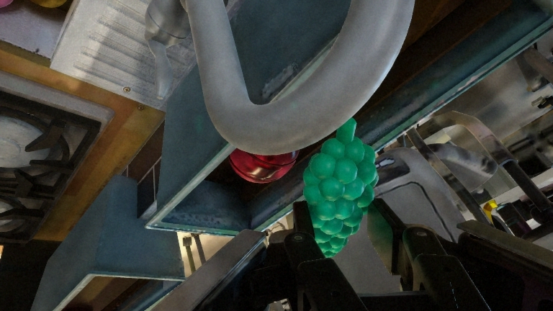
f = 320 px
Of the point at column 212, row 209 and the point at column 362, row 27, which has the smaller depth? The point at column 362, row 27
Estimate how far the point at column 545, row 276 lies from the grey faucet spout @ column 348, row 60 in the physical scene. 3.4 inches
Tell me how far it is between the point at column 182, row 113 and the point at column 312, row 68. 5.5 inches
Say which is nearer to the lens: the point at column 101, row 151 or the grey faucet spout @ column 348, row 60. The grey faucet spout @ column 348, row 60
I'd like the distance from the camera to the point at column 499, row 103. 64.3 inches
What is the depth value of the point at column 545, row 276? 3.7 inches
